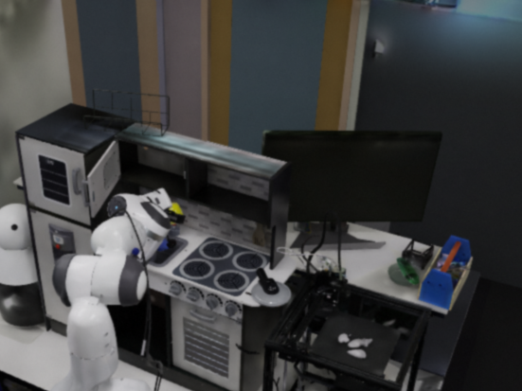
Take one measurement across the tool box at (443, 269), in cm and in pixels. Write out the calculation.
True size: about 12.4 cm
Opposite edges: (431, 264), (465, 280)
Size in pixels = sqrt((465 - 431)^2 + (280 - 264)^2) = 38 px
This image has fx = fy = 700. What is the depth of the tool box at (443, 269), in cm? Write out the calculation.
Depth = focal length * true size / size in pixels = 700 * 12.4 / 38 = 228.4 cm
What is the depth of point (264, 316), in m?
2.438
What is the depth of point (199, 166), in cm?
235.1
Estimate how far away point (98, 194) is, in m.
2.245
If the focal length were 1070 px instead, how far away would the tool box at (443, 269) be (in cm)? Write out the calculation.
Depth = focal length * true size / size in pixels = 1070 * 12.4 / 38 = 349.2 cm
